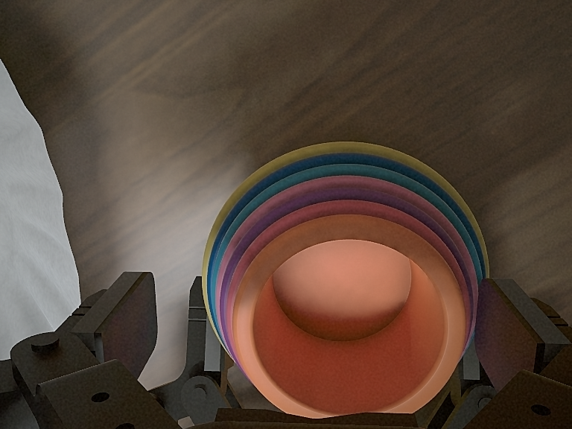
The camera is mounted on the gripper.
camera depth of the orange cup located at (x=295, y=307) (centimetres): 17.8
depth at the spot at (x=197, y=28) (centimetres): 19.4
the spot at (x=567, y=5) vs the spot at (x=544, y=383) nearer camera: spot at (x=544, y=383)
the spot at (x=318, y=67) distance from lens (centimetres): 19.5
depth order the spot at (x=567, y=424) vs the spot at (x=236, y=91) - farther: spot at (x=236, y=91)
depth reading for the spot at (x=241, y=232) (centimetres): 15.0
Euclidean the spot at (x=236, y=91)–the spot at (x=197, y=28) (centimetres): 2.5
